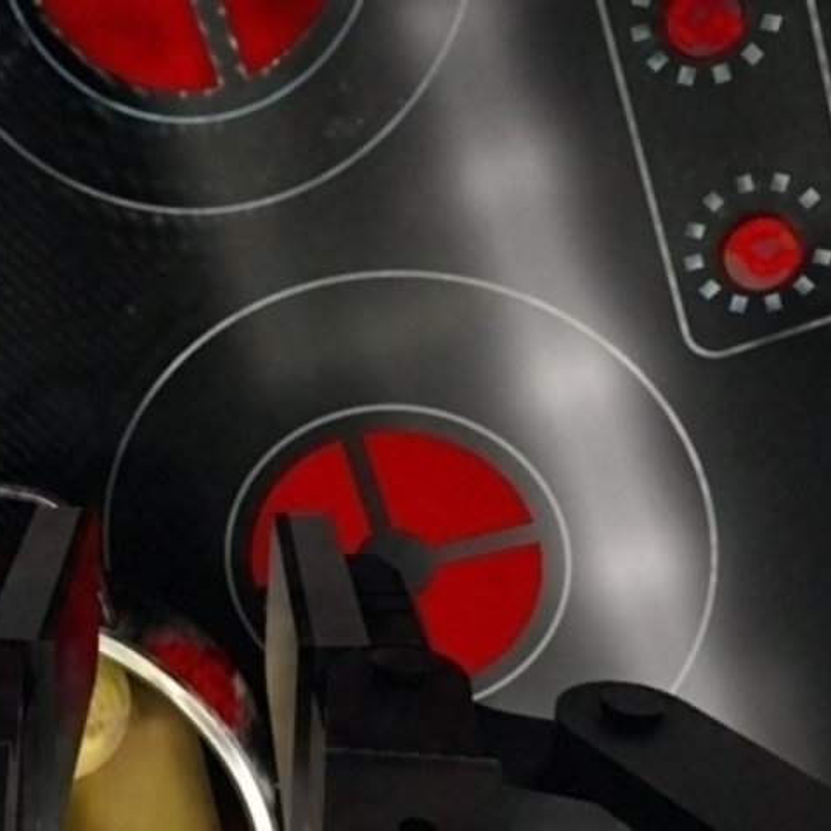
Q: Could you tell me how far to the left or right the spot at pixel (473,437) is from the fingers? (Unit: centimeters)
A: right: 4.7 cm
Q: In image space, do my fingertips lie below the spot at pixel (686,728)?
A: no
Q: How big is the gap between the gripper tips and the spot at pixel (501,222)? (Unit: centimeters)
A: around 9.5 cm
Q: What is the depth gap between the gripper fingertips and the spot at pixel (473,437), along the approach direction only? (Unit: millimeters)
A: around 77 mm
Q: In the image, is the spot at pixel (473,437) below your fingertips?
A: no
